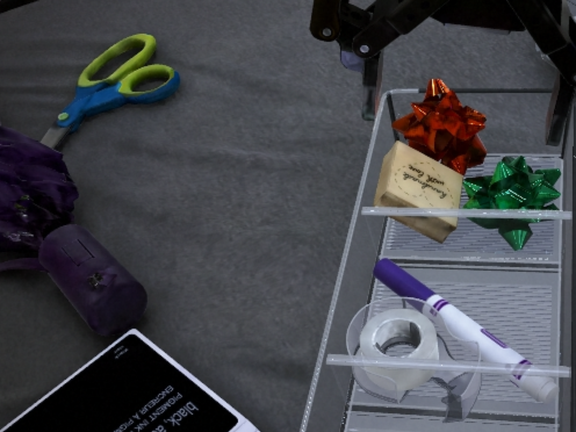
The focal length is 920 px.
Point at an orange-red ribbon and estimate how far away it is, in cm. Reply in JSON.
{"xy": [452, 143], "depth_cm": 62.1}
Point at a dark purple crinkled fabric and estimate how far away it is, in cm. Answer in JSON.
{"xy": [9, 184], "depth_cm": 60.2}
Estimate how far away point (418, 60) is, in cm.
73.8
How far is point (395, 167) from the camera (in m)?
0.575
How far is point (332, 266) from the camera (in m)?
0.589
